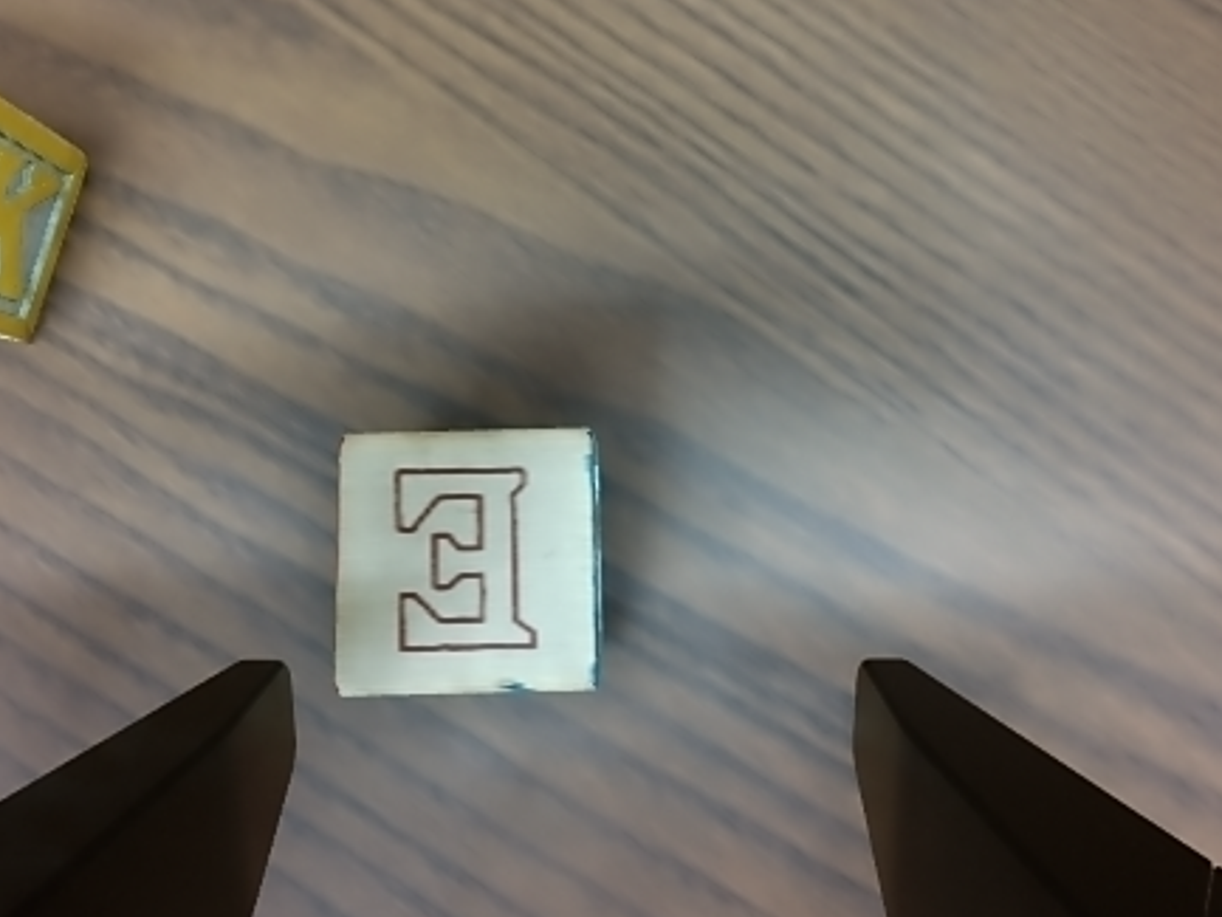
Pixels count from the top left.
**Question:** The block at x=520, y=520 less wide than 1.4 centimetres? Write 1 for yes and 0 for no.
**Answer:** 0

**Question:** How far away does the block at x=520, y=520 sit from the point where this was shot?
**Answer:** 12.4 centimetres

